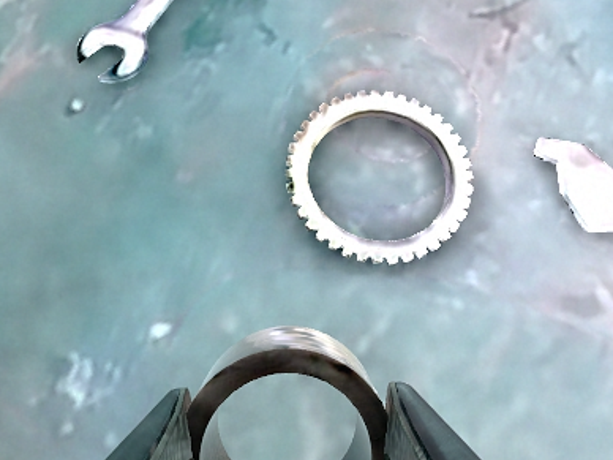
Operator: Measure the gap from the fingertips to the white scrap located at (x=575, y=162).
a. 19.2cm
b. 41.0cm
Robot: a
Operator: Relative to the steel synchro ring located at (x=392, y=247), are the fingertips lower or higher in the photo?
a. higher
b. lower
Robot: b
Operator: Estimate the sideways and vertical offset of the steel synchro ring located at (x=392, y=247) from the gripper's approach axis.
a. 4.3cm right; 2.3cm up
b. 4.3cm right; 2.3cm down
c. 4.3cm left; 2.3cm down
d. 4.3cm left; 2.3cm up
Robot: b
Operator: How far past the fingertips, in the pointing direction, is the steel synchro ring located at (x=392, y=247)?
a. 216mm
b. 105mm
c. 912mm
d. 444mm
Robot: b
